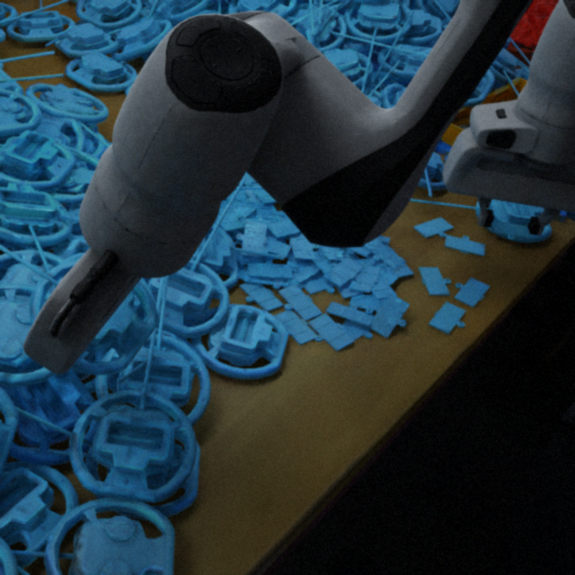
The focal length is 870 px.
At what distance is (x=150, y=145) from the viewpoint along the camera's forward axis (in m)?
0.509

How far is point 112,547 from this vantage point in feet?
2.270

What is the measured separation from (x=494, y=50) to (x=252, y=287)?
0.503 metres

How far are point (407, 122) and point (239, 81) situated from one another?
126 millimetres

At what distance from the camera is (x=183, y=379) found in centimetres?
81.0

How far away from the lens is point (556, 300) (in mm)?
1954

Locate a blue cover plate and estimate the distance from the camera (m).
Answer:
(293, 300), 0.993 m

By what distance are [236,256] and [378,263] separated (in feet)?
0.581

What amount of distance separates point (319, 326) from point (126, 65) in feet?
2.063

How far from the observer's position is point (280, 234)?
3.463 ft

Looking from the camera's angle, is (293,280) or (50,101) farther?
(50,101)

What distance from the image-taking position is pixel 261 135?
519mm

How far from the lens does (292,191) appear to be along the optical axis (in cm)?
57.9

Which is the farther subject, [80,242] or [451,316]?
[451,316]

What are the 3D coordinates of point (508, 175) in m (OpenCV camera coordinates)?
(0.263, -0.133, 1.031)

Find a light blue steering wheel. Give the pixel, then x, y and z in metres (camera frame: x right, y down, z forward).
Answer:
(148, 448), at (-0.120, 0.139, 0.746)

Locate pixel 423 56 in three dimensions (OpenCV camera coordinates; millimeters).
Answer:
(208, -353, 1321)

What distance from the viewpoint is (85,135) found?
1.139 meters
